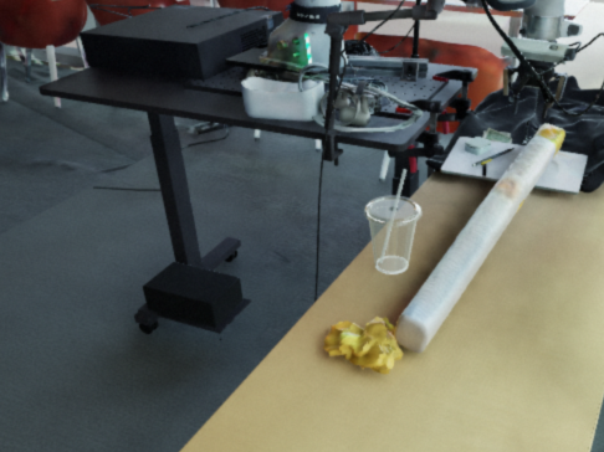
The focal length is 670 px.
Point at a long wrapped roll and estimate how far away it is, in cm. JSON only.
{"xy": [475, 244], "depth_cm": 110.5}
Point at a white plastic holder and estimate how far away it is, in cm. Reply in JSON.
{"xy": [291, 96], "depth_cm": 144.9}
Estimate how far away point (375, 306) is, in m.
1.075
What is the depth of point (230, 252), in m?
2.452
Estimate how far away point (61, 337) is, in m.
2.139
